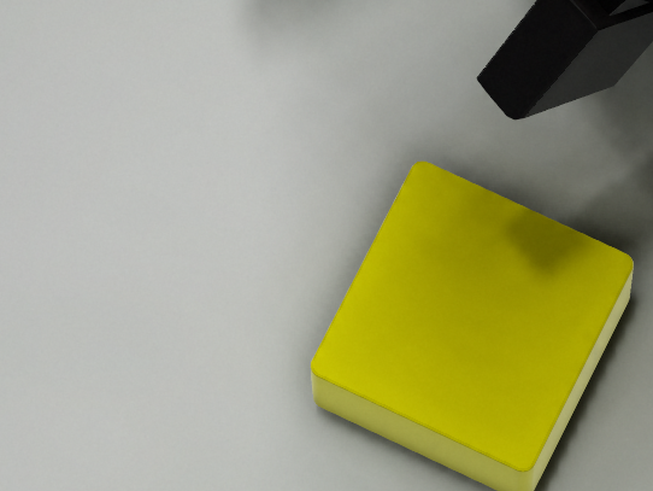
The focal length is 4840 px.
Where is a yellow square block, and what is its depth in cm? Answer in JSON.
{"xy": [506, 342], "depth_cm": 58.6}
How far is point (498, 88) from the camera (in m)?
0.536
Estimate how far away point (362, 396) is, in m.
0.585
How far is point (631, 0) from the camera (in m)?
0.528
